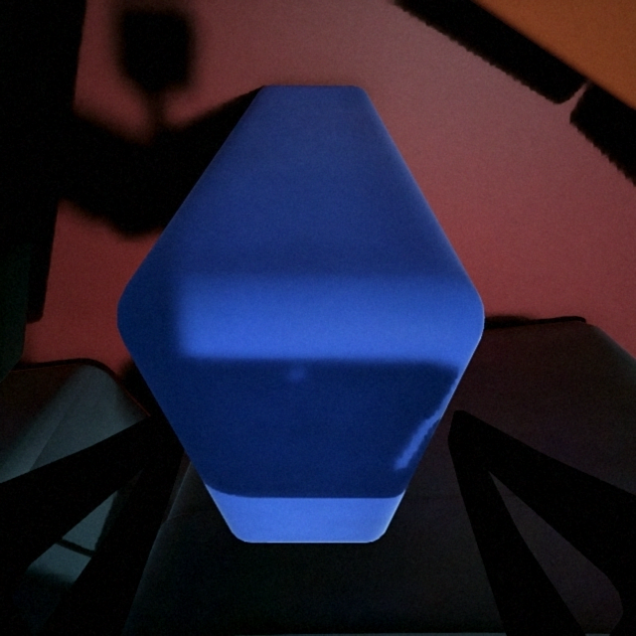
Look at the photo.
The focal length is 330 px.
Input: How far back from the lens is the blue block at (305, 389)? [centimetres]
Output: Looking through the camera, the blue block at (305, 389) is about 7.0 cm away.
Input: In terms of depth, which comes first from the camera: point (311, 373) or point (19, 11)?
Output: Comparing point (311, 373) with point (19, 11), the nearer to the camera is point (311, 373).
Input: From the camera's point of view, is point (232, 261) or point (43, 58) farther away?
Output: Checking point (43, 58) against point (232, 261), the farther from the camera turns out to be point (43, 58).
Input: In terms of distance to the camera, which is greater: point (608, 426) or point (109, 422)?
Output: Between point (109, 422) and point (608, 426), the one that lies farther from the camera is point (109, 422).
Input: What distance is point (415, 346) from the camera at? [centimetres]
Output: The estimated depth of point (415, 346) from the camera is 6.1 cm.
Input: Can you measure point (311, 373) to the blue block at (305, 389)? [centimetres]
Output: A straight line from point (311, 373) to the blue block at (305, 389) would be 0.6 cm long.
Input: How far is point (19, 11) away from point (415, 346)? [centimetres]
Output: Point (19, 11) and point (415, 346) are 19.4 cm apart.
